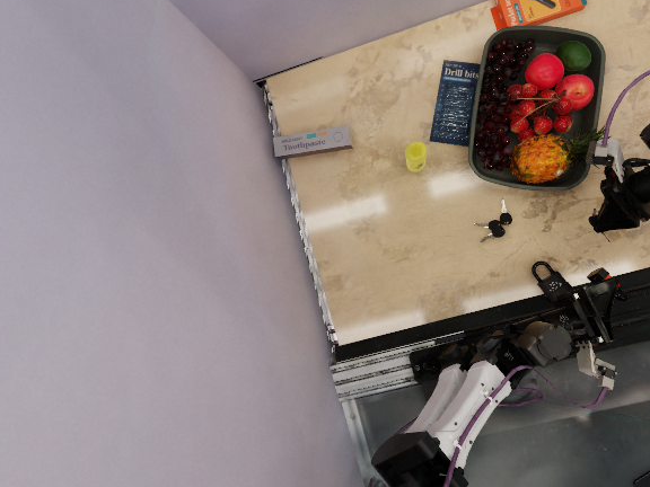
Input: Can the hand, opened 0.031 m, get around the red fruit at (546,74)? (Y/N)
Output: N
Input: Between the dark purple grapes at (500,54) and the orange box at (535,0), what's the distance? In metres, please.
Output: 0.147
